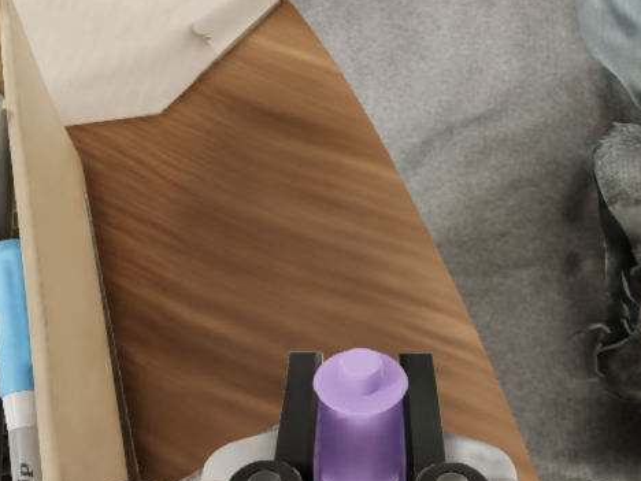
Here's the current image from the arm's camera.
- pixel (256, 351) camera range: 38 centimetres.
- pixel (293, 439) depth value: 16 centimetres.
- estimated depth of pixel (8, 263): 32 centimetres.
- deeper of pixel (454, 43) and pixel (454, 440): Pixel (454, 43).
